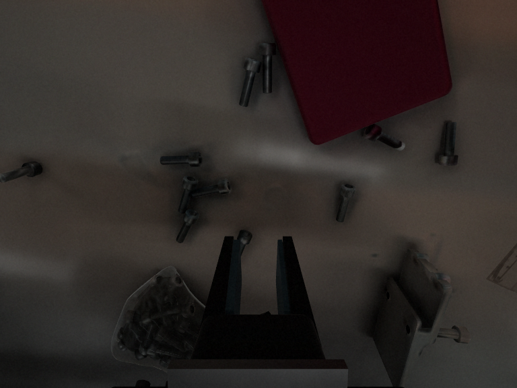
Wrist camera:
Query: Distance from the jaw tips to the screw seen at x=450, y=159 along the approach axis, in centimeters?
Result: Roughly 5.6 cm ahead of the tips.
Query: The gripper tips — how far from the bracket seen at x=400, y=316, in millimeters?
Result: approx 117 mm
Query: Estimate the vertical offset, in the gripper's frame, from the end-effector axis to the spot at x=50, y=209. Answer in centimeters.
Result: It's 1.2 cm down.
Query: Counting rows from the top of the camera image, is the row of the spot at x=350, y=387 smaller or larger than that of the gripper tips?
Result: The row number is larger for the spot at x=350, y=387.
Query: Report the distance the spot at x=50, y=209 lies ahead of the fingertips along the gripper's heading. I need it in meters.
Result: That'd be 0.062 m.
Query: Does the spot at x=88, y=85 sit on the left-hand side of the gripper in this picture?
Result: yes
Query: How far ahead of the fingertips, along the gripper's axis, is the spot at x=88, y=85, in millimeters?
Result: The spot at x=88, y=85: 78 mm.
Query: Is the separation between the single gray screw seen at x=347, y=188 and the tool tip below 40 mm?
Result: no
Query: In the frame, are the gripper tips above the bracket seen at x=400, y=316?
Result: Yes.
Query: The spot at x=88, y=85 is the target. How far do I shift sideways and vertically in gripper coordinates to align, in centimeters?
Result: Go 10.3 cm left and 6.9 cm up.
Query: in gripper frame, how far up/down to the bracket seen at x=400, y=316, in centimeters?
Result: It's 6.6 cm down in the gripper's frame.
